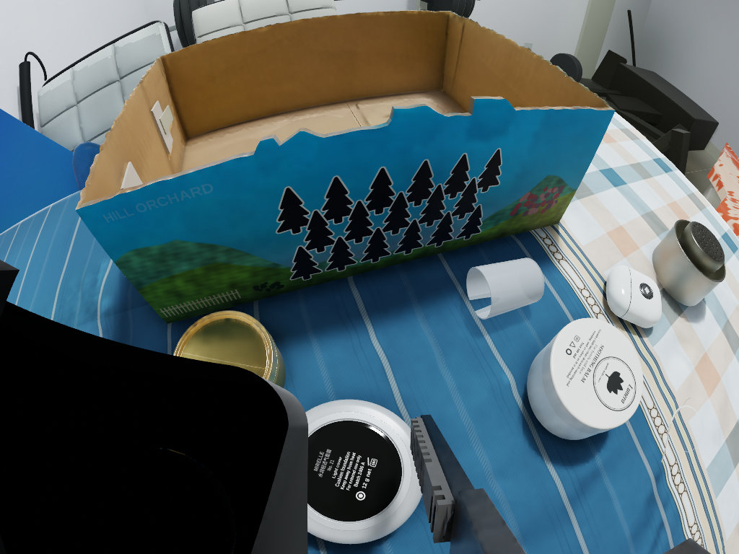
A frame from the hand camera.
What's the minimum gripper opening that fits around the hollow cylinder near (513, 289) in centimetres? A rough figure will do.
approx. 3 centimetres
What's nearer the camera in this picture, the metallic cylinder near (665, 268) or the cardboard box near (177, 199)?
the cardboard box
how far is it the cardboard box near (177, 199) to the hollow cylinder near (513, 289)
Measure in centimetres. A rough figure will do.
approx. 19 centimetres
